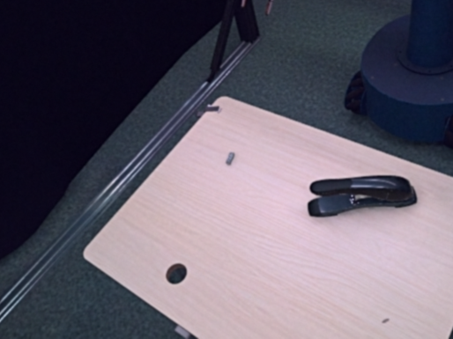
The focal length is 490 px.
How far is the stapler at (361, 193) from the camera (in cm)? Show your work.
Actual size ≈ 22.7 cm
Edge pixels: (312, 199), (414, 188)
Size in pixels = √((414 − 312)² + (199 − 188)²) = 103 px
Distance from the camera = focal length × actual size / size in pixels = 490 × 22.7 / 103 = 108.0 cm
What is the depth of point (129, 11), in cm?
232.3
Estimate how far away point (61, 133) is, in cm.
213.1
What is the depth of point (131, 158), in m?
2.264
